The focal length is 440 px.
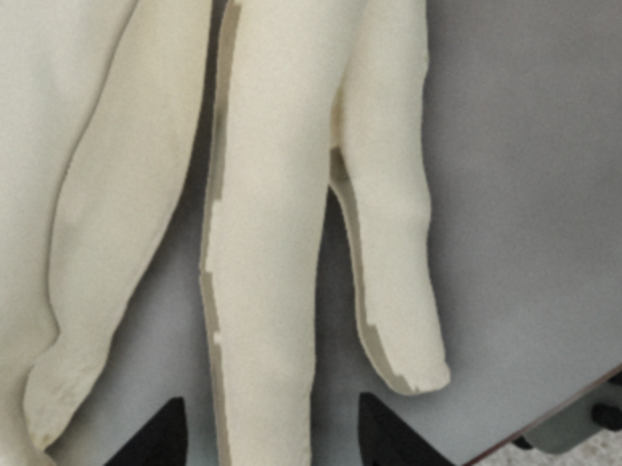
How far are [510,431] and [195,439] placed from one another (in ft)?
0.316

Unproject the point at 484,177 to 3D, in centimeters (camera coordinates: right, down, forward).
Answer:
(5.7, -1.9, 15.5)

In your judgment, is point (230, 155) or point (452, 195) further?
point (452, 195)

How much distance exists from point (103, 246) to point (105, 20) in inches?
2.37

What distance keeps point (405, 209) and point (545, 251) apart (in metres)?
0.053

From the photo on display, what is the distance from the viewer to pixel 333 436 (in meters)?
0.139

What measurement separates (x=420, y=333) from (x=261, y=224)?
5.5 centimetres

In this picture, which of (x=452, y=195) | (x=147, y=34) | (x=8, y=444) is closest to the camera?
(x=8, y=444)

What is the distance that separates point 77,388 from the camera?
12.3 cm

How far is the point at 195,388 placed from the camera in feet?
0.446

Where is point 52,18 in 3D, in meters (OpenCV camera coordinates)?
(-0.063, -0.052, 0.098)

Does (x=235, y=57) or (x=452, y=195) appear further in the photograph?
(x=452, y=195)

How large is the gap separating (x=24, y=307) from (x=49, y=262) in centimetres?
1.4

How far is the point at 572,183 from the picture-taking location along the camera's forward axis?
0.158 m

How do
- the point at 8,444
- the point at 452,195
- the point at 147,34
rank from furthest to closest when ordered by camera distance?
the point at 452,195
the point at 147,34
the point at 8,444

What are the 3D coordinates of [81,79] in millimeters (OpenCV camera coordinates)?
(-58, -39, 103)

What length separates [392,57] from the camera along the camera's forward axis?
13.6cm

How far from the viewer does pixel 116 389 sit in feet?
0.437

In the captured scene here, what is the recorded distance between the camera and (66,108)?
10.3cm

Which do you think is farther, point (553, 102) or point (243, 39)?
point (553, 102)

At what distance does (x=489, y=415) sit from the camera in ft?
0.474

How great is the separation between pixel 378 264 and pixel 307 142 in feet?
0.136

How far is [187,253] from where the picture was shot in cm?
14.1
